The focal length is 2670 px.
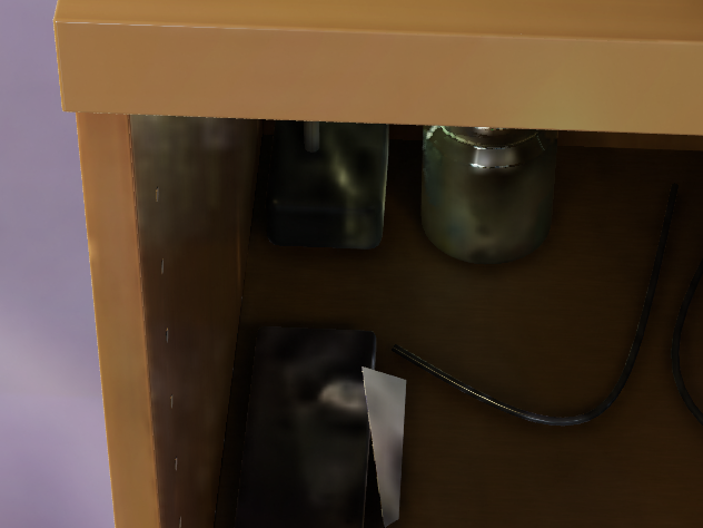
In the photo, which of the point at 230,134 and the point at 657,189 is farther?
the point at 657,189

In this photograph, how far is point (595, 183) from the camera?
4.088 feet

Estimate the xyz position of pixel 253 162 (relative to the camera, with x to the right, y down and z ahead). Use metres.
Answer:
(-0.045, -0.047, 1.227)

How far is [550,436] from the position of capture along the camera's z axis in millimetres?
1130

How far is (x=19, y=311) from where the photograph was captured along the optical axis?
1.412 metres

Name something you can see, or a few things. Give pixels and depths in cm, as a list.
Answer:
- flat whitish strip (383,403): 113.0 cm
- dark rectangular block (291,379): 113.4 cm

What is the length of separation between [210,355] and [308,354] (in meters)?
0.096

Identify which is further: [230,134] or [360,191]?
[360,191]

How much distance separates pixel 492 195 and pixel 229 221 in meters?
0.127

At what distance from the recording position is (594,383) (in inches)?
45.37

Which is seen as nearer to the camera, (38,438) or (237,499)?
(237,499)

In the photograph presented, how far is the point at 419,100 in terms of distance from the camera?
0.741 metres

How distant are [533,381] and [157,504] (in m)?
0.299

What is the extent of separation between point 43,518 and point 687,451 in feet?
1.701

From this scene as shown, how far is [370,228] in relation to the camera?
119.9 centimetres

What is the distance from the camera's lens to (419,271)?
120.3cm

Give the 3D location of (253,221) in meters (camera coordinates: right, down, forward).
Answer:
(-0.045, -0.020, 1.227)

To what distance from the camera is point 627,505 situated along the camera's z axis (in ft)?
3.617
